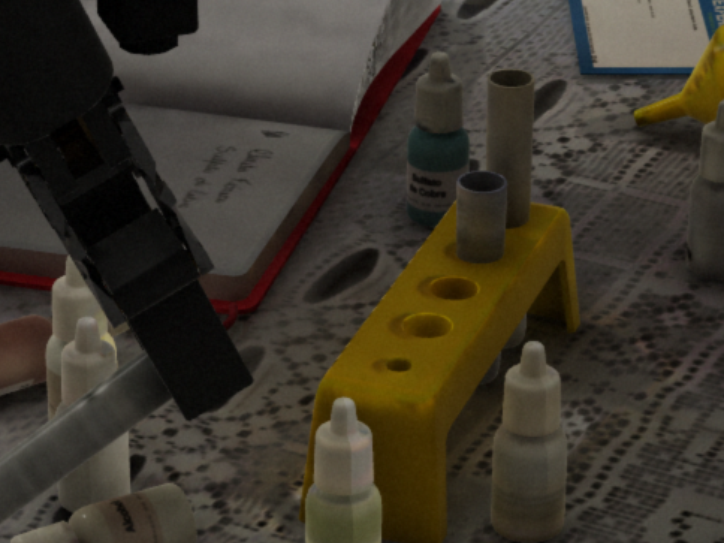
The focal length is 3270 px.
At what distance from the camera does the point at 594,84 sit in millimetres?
1349

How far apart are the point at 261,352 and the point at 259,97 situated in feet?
0.571

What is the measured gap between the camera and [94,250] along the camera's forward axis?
36.42 inches

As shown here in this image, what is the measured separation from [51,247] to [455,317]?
0.622 feet

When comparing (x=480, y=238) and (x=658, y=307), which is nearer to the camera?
(x=480, y=238)

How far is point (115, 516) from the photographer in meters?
1.013

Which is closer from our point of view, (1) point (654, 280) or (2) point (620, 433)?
(2) point (620, 433)

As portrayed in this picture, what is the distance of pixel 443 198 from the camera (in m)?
1.227

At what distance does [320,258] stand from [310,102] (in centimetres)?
9.9

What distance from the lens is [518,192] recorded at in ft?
3.679

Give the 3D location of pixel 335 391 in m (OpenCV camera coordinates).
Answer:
(-0.008, 0.038, 1.033)

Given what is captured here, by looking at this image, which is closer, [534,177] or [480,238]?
[480,238]

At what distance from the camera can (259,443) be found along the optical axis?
1097 mm

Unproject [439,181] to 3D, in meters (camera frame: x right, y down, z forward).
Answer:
(0.029, -0.034, 1.224)

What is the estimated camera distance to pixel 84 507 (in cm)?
101.7

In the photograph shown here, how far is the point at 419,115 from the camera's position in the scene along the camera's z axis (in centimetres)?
121.8

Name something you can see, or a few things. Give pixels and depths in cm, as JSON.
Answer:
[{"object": "white dropper bottle", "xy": [539, 465], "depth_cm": 102.8}]

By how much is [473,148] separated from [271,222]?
0.392 ft
